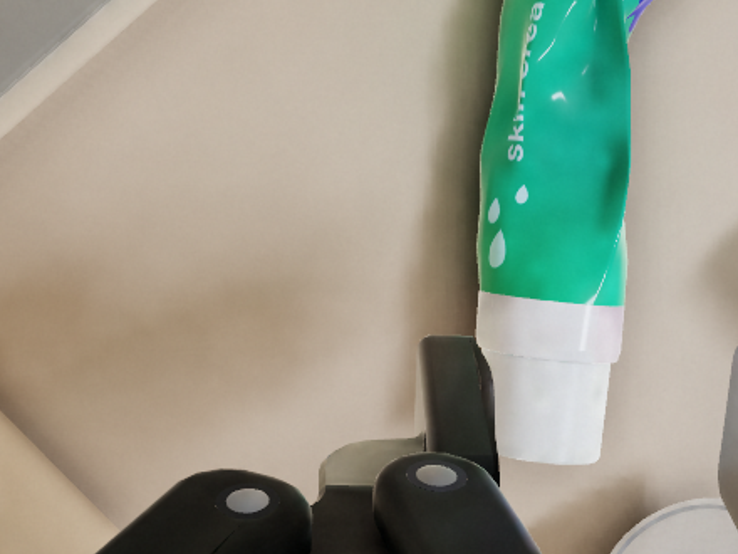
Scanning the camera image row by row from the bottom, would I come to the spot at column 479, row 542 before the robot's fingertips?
Yes.
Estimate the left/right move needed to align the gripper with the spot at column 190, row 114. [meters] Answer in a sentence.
The left/right displacement of the spot at column 190, row 114 relative to the tool tip is 0.06 m to the left.
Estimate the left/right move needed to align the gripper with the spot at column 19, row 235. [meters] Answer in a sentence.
The left/right displacement of the spot at column 19, row 235 relative to the tool tip is 0.09 m to the left.
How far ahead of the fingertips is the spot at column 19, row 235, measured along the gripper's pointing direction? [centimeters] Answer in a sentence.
The remaining forward travel before the fingers are even with the spot at column 19, row 235 is 5 cm.
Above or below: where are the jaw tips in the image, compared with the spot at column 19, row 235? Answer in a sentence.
The jaw tips appear below the spot at column 19, row 235 in the image.
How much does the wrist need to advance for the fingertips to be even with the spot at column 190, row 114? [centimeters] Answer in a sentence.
The axial distance from the jaws to the spot at column 190, row 114 is 6 cm.
